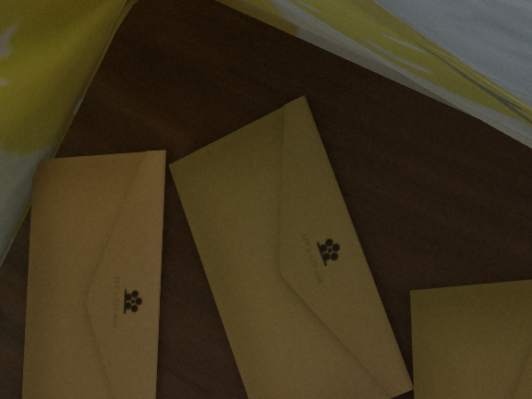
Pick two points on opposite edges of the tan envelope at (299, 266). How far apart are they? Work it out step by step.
Actual size ≈ 10.7 cm
Edges: (214, 298), (360, 244)
Size in the image = √((360 - 214)² + (298 - 244)²) = 156 px
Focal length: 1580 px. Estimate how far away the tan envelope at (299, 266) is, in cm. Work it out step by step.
Distance from the camera = focal length · actual size / size in the image = 1580 · 10.7 / 156 = 108.4 cm
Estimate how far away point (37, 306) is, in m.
1.130
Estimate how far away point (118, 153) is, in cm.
111.1
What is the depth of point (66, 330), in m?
1.117
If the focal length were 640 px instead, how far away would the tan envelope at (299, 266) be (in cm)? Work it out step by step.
Distance from the camera = focal length · actual size / size in the image = 640 · 10.7 / 156 = 43.9 cm
